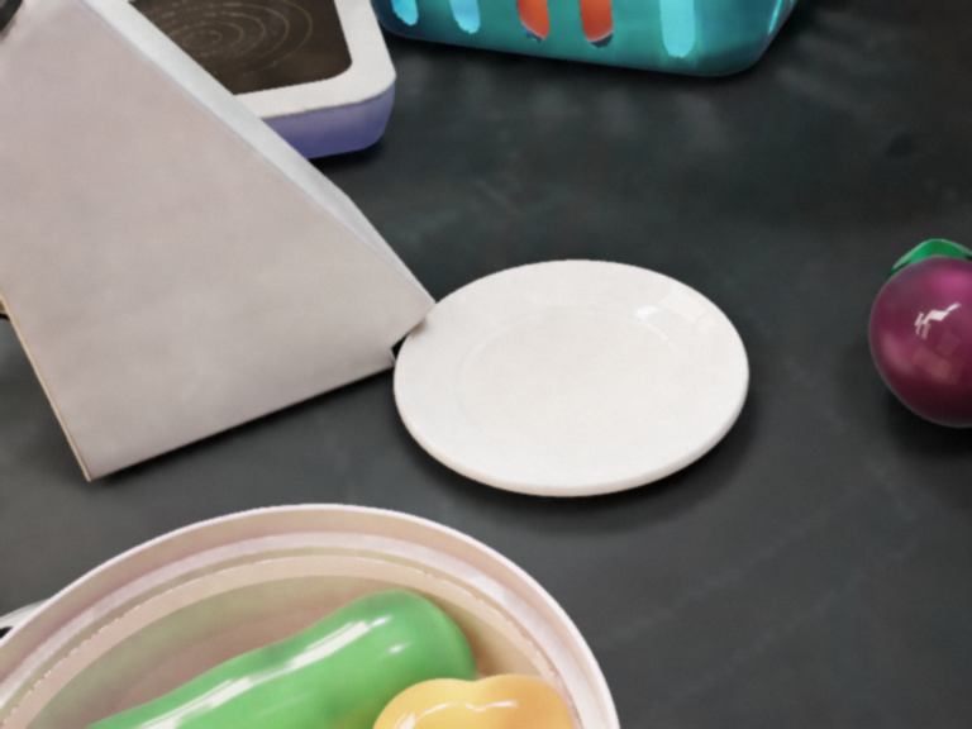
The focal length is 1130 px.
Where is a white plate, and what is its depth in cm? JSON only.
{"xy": [473, 392], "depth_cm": 32.4}
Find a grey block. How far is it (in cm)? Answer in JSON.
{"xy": [228, 234], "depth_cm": 28.6}
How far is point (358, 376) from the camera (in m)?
0.33
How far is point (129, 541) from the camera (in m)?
0.30
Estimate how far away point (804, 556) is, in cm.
27.4
